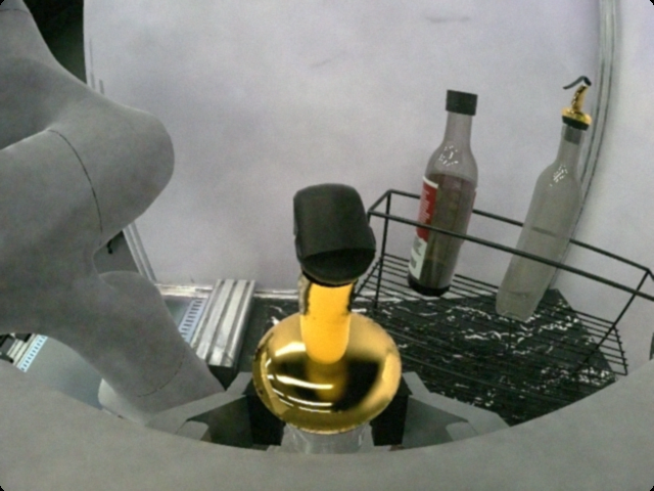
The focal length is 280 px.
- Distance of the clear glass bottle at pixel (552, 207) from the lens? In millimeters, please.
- About 218 millimetres.
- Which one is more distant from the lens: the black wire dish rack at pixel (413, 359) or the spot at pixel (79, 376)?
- The spot at pixel (79, 376).
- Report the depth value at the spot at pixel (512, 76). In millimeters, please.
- About 349 millimetres.
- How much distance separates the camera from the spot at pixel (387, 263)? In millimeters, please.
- About 565 millimetres.
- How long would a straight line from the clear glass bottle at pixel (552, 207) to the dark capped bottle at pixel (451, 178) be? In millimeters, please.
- About 115 millimetres.
